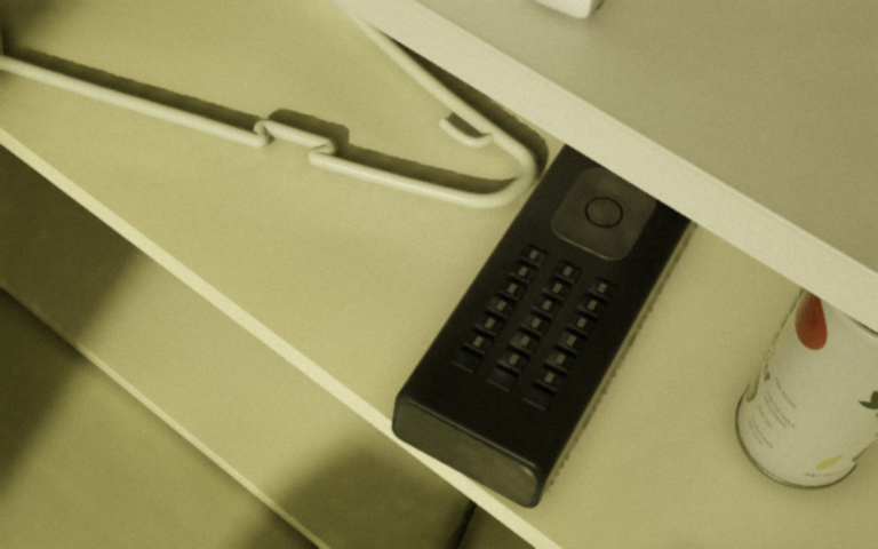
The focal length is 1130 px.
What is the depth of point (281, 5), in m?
0.469
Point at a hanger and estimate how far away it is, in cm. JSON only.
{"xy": [322, 157], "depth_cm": 41.8}
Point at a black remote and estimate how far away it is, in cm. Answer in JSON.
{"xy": [541, 350], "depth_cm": 35.4}
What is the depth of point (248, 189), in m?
0.415
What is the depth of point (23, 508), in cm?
55.0
